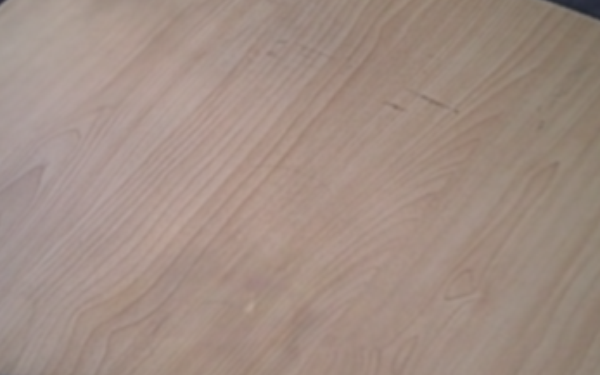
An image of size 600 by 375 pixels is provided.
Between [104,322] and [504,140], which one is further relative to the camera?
[504,140]

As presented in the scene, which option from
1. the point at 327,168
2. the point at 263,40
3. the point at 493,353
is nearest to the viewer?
the point at 493,353

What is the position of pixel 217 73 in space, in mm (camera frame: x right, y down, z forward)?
(-58, -79, 1361)

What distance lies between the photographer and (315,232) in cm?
125.0

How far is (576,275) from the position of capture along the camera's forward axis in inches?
48.59

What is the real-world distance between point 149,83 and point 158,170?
0.088 metres

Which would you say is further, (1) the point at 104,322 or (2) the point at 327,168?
(2) the point at 327,168

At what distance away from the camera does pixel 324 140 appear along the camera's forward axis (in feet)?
4.314

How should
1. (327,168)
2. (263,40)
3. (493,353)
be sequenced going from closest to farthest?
(493,353) < (327,168) < (263,40)

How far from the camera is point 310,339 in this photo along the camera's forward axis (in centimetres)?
118.1

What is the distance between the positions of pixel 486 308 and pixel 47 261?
27.4cm

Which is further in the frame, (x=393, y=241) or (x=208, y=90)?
(x=208, y=90)

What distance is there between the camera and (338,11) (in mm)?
1420

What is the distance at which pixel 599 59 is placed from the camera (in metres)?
1.395

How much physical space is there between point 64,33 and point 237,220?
0.223 meters

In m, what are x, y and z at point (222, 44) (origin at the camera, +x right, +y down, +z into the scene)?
(-0.055, -0.101, 1.385)

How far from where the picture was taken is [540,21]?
142.3 cm

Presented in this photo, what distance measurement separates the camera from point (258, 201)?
126.8cm

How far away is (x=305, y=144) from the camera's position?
131.1cm

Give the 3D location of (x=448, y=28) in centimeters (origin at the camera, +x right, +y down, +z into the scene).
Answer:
(10.7, -11.4, 141.2)

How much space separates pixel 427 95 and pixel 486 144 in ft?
0.200

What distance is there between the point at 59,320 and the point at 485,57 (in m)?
0.386

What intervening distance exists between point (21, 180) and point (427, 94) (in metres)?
0.289
